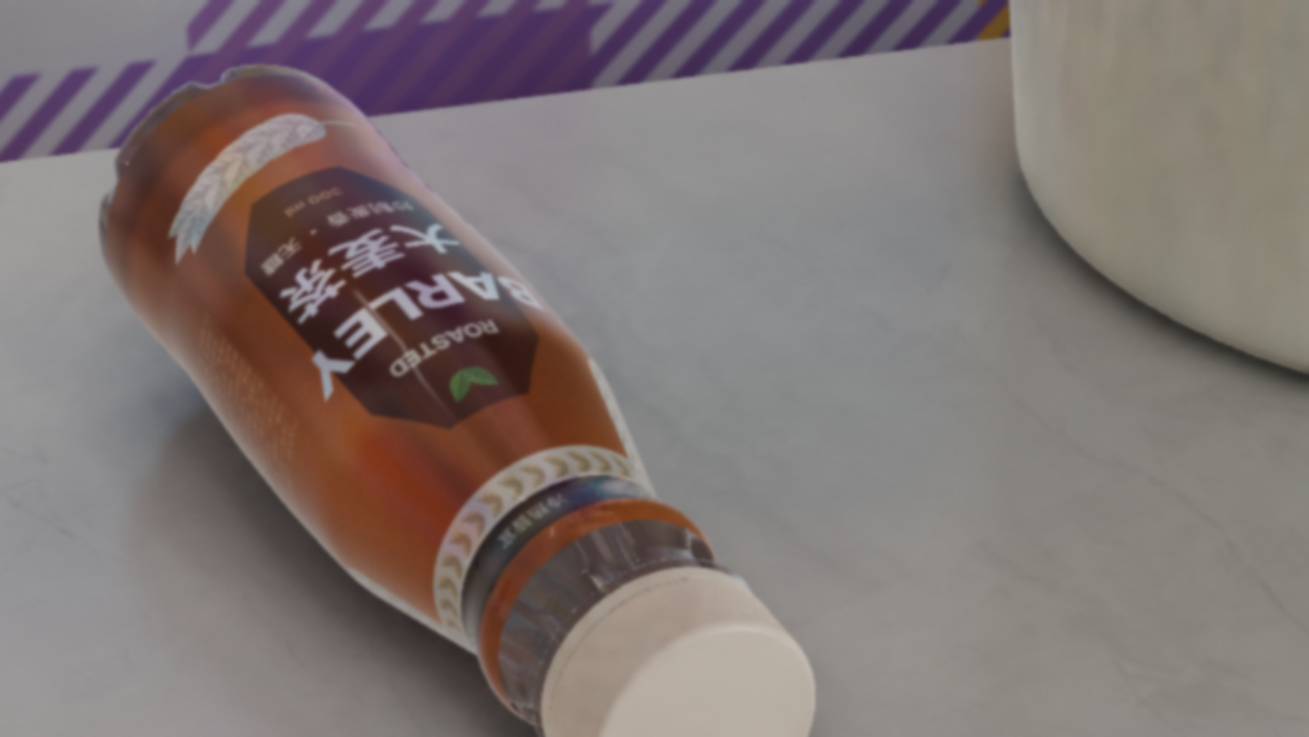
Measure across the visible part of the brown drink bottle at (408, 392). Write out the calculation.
Real size ~ 5.4 cm
Edges: (285, 504), (530, 284)
Apparent size = sqrt((530 - 285)**2 + (504 - 284)**2) = 329 px
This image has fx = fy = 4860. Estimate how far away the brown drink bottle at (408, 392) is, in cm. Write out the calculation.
Distance = focal length * real size / apparent size = 4860 * 5.4 / 329 = 79.8 cm
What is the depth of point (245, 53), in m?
1.043
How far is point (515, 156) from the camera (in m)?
0.954
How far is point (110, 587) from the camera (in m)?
0.818
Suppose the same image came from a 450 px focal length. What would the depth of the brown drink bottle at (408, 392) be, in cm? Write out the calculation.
Distance = focal length * real size / apparent size = 450 * 5.4 / 329 = 7.4 cm
